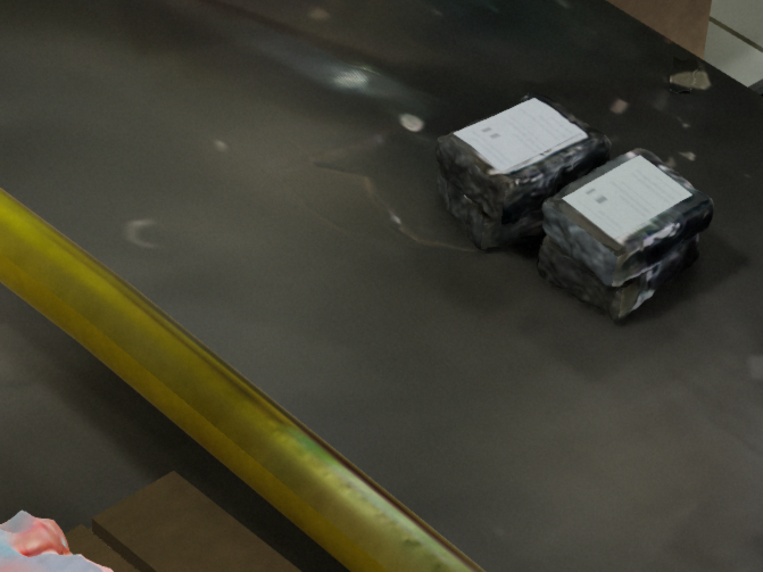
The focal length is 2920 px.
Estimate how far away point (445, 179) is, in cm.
376.4
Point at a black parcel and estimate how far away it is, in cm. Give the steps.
Position in the image: (633, 192)
Edges: (596, 168), (660, 263)
Size in pixels = √((660 − 596)² + (263 − 168)²) = 115 px
Actual size ≈ 15.1 cm
Distance = focal length × actual size ÷ size in pixels = 2920 × 15.1 ÷ 115 = 383.4 cm
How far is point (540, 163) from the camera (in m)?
3.666
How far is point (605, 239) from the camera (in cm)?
356.7
